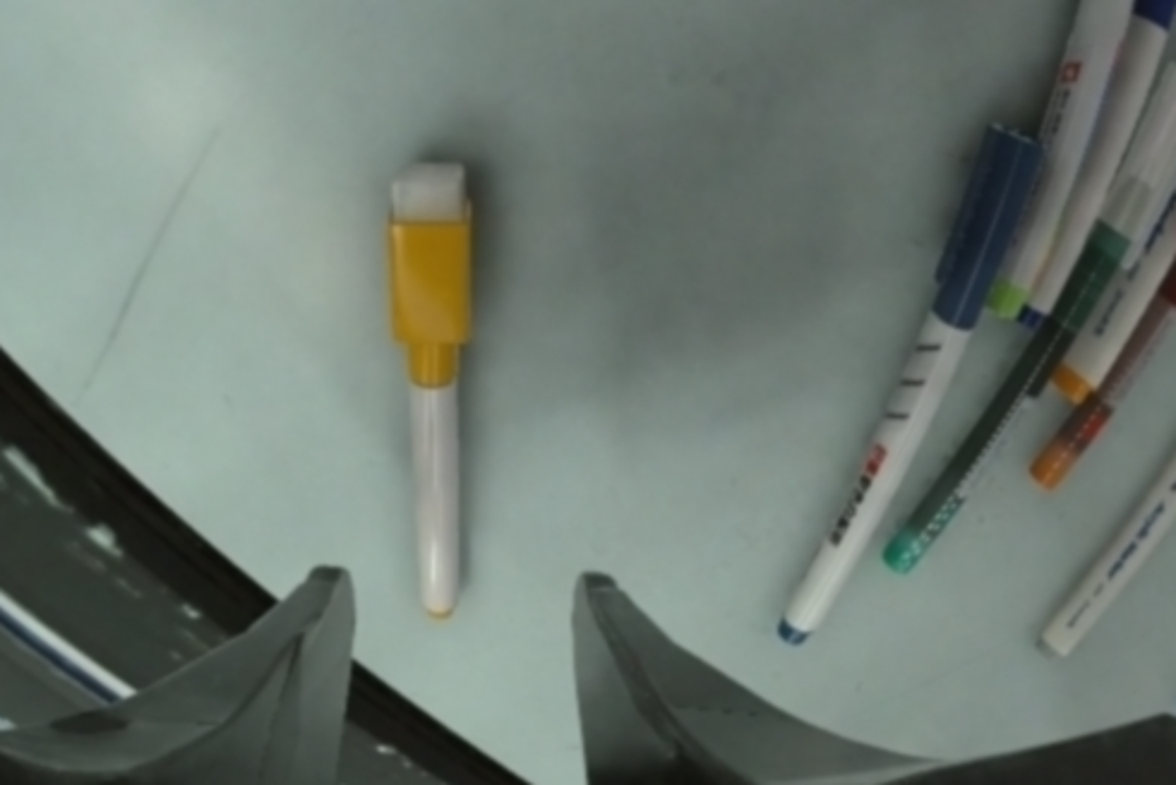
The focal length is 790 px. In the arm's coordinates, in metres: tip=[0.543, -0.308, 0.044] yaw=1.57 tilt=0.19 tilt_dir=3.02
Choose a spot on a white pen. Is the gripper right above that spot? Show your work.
White pen: at (438, 438)
Going straight down, the gripper lands at: (466, 440)
Error right in the picture ≈ -0.006 m
Error up in the picture ≈ 0.009 m
Picture right, in the arm's axes = (cos(yaw), sin(yaw)) = (cos(1.57), sin(1.57)) = (0.001, 1.000)
Picture up, in the arm's axes = (-sin(yaw), cos(yaw)) = (-1.000, 0.001)
Move = error right × picture right + error up × picture up = -0.006 × (0.001, 1.000) + 0.009 × (-1.000, 0.001) = (-0.009, -0.006) m
Goal = tip + move = (0.543, -0.308) + (-0.009, -0.006) = (0.534, -0.314) m
Length of the move = √((-0.009)² + (-0.006)²) = 0.011 m
Lined up (within 0.02 m)? 0.011 < 0.02, so yes
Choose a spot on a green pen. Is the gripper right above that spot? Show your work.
Green pen: at (1018, 404)
Going straight down, the gripper lands at: (466, 440)
Error right in the picture ≈ 0.125 m
Error up in the picture ≈ 0.017 m
Picture right, in the arm's axes = (cos(yaw), sin(yaw)) = (cos(1.57), sin(1.57)) = (0.001, 1.000)
Picture up, in the arm's axes = (-sin(yaw), cos(yaw)) = (-1.000, 0.001)
Move = error right × picture right + error up × picture up = 0.125 × (0.001, 1.000) + 0.017 × (-1.000, 0.001) = (-0.017, 0.125) m
Goal = tip + move = (0.543, -0.308) + (-0.017, 0.125) = (0.526, -0.183) m
Length of the move = √((-0.017)² + 0.125²) = 0.126 m
Lined up (within 0.02 m)? 0.126 ≥ 0.02, so no
